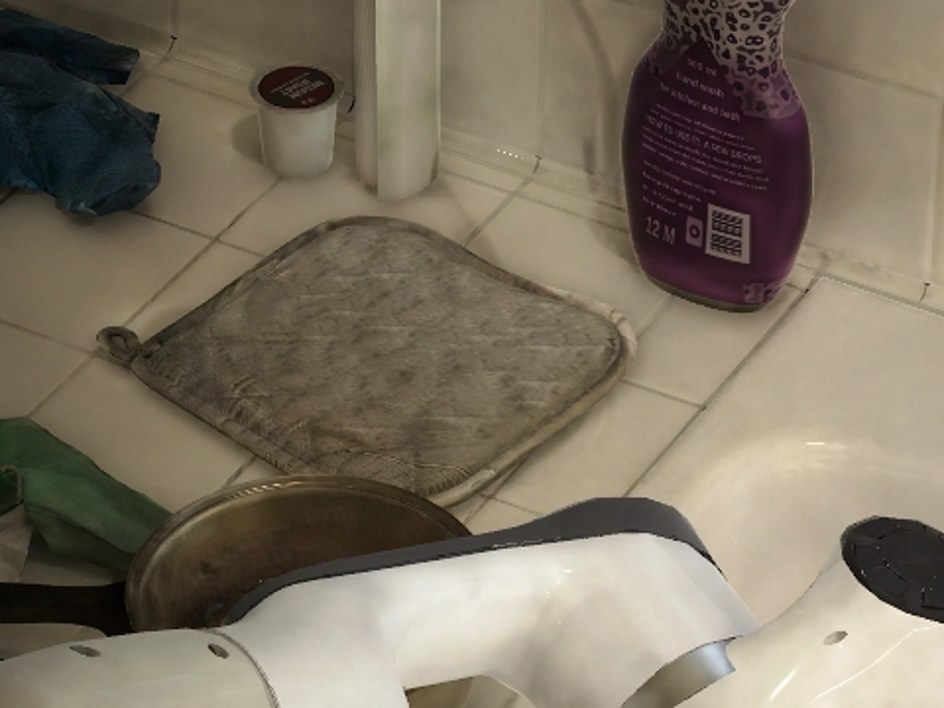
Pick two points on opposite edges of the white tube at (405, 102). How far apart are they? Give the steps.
Real size ≈ 4.3 cm
Endpoints: (356, 102), (440, 102)
Size in pixels = 440 − 356 = 84 px
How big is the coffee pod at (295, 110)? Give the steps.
Real size ≈ 6.1 cm
Endpoints: (295, 61), (295, 178)
Size in pixels = 178 − 61 = 117 px
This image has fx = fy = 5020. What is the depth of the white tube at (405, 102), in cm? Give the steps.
Depth = focal length × real size / size in pixels = 5020 × 4.3 / 84 = 257.0 cm
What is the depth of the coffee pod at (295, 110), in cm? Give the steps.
Depth = focal length × real size / size in pixels = 5020 × 6.1 / 117 = 261.7 cm
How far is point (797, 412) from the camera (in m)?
2.441
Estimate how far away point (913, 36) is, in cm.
243.7
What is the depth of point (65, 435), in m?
2.411
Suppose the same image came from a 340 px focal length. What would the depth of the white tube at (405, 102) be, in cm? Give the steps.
Depth = focal length × real size / size in pixels = 340 × 4.3 / 84 = 17.4 cm
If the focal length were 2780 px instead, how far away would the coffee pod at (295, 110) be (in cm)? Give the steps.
Depth = focal length × real size / size in pixels = 2780 × 6.1 / 117 = 144.9 cm
